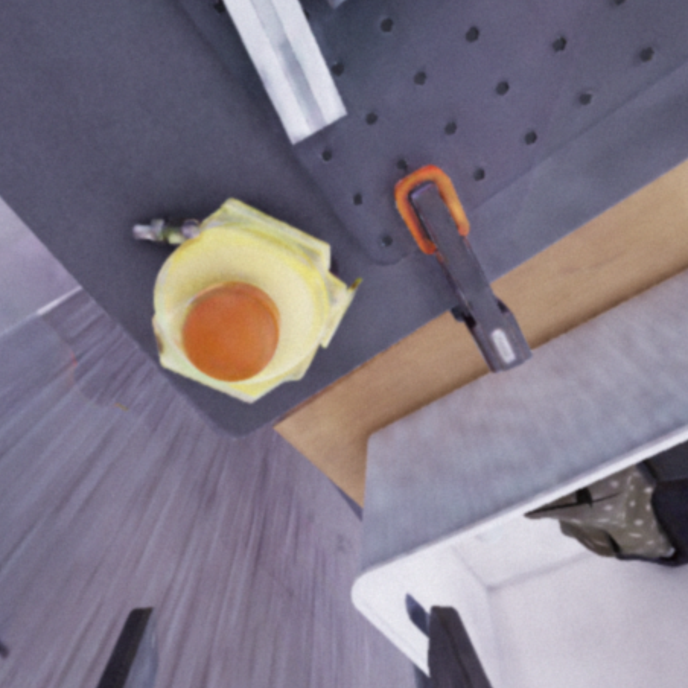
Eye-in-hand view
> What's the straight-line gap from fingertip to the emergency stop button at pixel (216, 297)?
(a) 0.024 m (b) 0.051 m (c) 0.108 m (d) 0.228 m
(c) 0.108 m
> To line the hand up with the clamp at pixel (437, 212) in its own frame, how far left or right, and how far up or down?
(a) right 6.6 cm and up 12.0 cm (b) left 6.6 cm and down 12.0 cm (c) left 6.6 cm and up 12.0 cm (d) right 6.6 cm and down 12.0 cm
(a) right 6.6 cm and up 12.0 cm
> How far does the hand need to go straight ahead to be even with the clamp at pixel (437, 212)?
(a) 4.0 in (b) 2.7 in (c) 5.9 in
(a) 4.0 in
